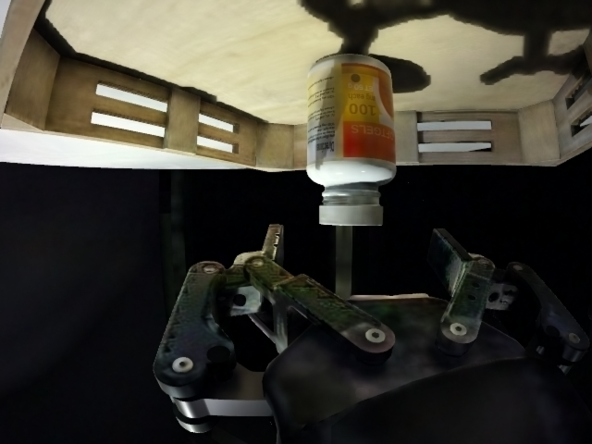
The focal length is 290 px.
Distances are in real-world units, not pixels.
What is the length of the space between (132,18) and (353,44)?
119 millimetres

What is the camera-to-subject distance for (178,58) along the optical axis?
0.501 ft

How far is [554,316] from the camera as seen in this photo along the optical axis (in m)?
0.073

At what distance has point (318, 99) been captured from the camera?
0.526 feet

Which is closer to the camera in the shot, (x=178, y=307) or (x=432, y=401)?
(x=432, y=401)

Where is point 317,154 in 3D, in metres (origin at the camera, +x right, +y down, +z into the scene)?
(0.012, -0.038, 0.162)

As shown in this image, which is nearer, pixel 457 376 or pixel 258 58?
pixel 457 376

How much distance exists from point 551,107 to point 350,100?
173mm

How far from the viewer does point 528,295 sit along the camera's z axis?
0.300 feet

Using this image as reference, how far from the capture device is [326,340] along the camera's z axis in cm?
7.8

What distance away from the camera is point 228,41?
139mm

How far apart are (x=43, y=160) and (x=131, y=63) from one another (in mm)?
460

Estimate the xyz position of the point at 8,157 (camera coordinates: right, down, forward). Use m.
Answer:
(-0.522, -0.117, 0.339)

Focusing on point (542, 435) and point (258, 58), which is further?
point (258, 58)

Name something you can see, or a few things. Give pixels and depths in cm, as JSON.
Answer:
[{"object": "white bottle lid", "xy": [363, 214], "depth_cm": 16.0}]

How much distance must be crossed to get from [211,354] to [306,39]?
0.506 ft

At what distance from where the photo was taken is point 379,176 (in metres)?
0.157

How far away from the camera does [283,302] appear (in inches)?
3.62
